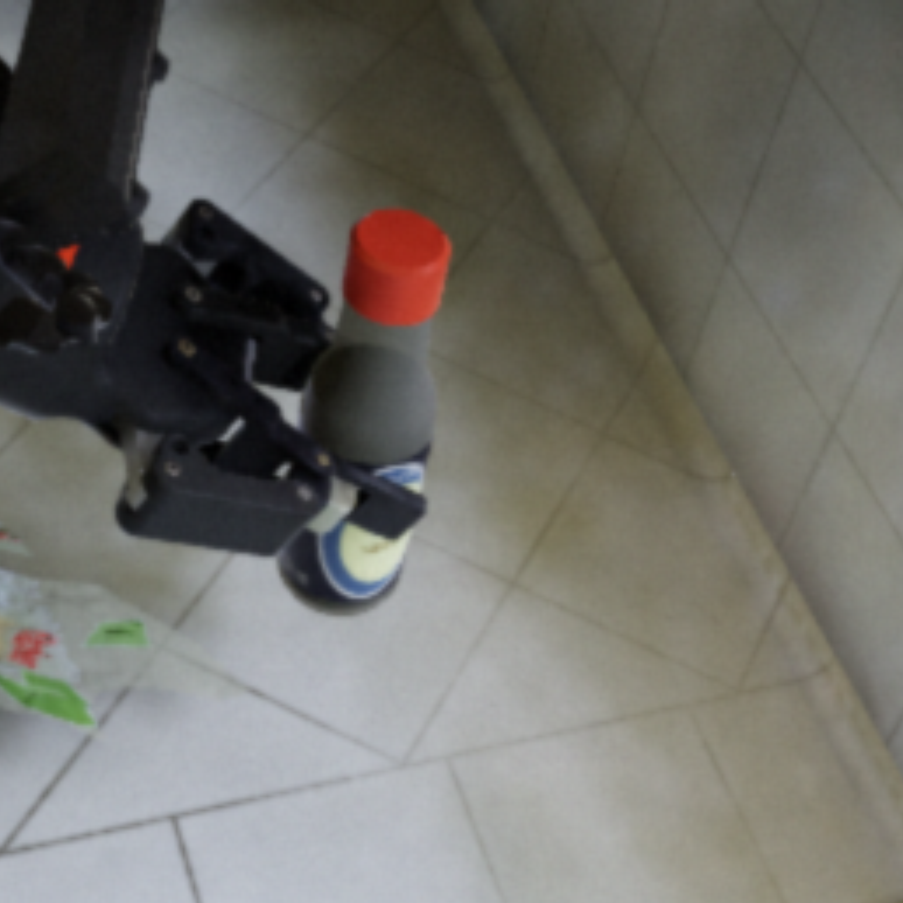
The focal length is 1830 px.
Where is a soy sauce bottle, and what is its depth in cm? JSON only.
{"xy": [369, 383], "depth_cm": 60.3}
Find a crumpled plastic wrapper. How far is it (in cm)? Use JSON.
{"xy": [71, 631], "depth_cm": 71.0}
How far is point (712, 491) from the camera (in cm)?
86.7
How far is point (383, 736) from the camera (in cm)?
73.3
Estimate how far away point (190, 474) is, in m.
0.564
